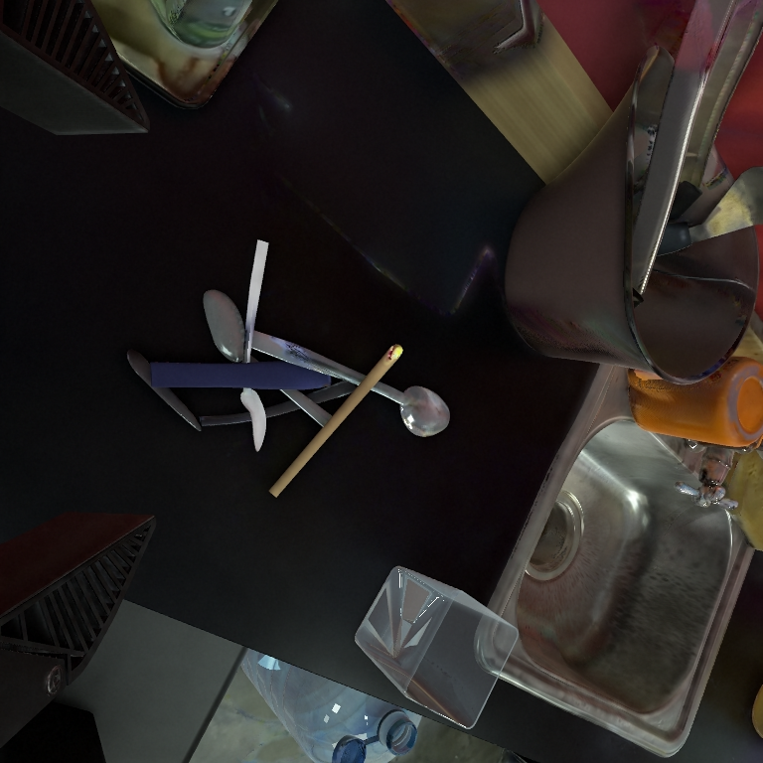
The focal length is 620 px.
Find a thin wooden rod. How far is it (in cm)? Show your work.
Location: (375, 373)
Opposite edges: (271, 493), (400, 345)
Apparent size = sqrt((400 - 271)^2 + (493 - 345)^2) = 196 px
Real size: about 13.6 cm
Depth = focal length * real size / apparent size = 620 * 13.6 / 196 = 43.0 cm
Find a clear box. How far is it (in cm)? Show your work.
Location: (468, 658)
Opposite edges: (369, 610), (497, 677)
Apparent size = sqrt((497 - 369)^2 + (677 - 610)^2) = 144 px
Real size: about 10.4 cm
Depth = focal length * real size / apparent size = 620 * 10.4 / 144 = 44.8 cm
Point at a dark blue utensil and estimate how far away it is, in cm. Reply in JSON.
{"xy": [163, 378], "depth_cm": 37.2}
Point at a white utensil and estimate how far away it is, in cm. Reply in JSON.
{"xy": [246, 356], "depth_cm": 41.1}
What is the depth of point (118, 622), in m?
1.036
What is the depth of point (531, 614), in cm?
75.2
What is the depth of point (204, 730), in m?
1.134
